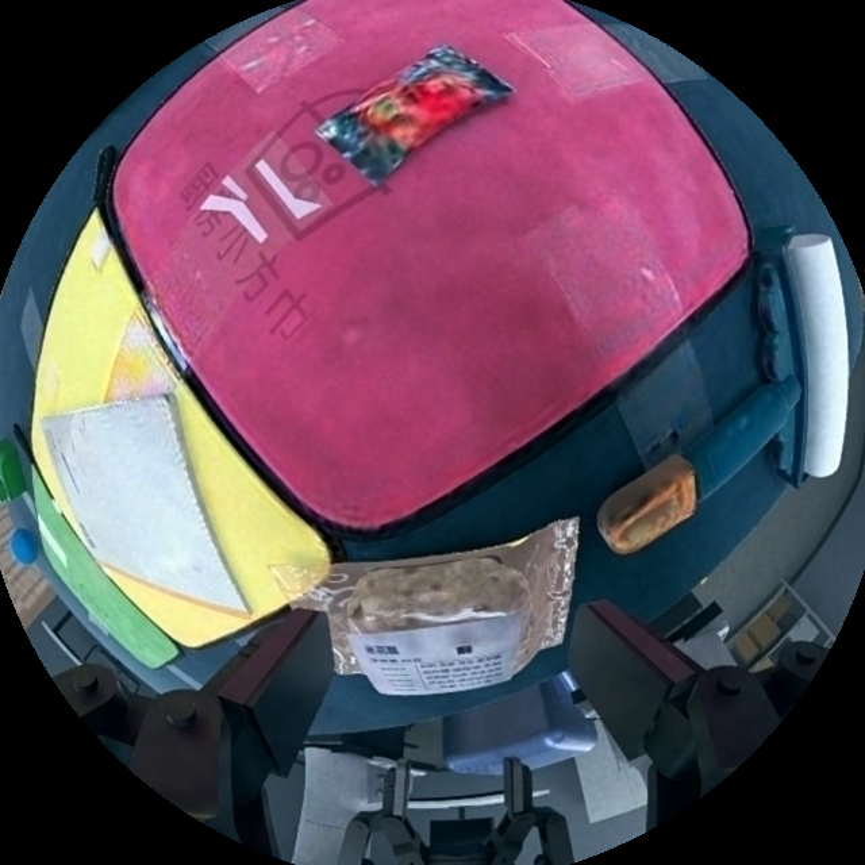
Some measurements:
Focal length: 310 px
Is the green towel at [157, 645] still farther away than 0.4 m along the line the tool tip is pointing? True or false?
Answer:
false
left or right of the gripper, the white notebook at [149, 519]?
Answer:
left
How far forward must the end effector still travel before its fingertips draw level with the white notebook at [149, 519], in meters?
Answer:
roughly 0.070 m
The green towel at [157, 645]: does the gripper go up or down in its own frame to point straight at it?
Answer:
down
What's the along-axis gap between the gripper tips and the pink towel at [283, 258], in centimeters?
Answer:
roughly 2.9 cm
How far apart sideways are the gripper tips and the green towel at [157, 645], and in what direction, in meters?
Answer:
left: 0.344 m
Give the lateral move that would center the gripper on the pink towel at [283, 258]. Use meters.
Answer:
left: 0.062 m
